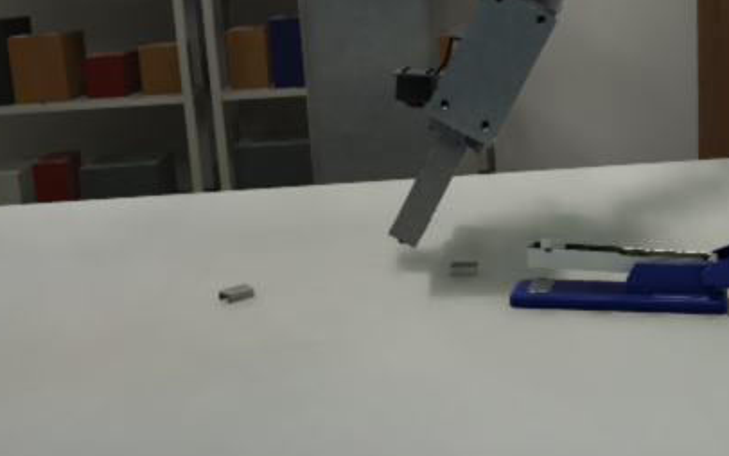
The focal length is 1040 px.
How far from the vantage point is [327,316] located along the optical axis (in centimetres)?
61.4

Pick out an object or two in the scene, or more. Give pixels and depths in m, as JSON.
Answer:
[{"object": "blue stapler", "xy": [645, 289], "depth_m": 0.580}]

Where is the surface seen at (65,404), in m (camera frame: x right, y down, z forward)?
(-0.144, 0.085, 0.519)

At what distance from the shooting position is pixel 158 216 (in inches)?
35.73

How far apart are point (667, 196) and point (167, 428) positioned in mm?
503

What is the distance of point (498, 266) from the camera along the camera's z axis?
68.5 centimetres

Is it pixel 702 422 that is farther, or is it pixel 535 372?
pixel 535 372

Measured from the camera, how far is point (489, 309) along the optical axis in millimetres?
603

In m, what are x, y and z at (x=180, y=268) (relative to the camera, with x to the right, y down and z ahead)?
(-0.128, 0.028, 0.741)

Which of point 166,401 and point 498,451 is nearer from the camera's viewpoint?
point 498,451

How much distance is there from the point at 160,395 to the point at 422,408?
0.13 meters

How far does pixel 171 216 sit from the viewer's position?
0.90 meters

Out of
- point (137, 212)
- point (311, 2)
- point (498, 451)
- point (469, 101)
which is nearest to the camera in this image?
point (498, 451)

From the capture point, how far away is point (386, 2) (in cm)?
113.6

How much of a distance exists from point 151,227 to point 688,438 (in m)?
0.55

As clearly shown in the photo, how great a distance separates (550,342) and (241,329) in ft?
0.58

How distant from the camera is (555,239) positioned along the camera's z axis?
59.4 centimetres

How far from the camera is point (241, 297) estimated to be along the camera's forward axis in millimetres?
657
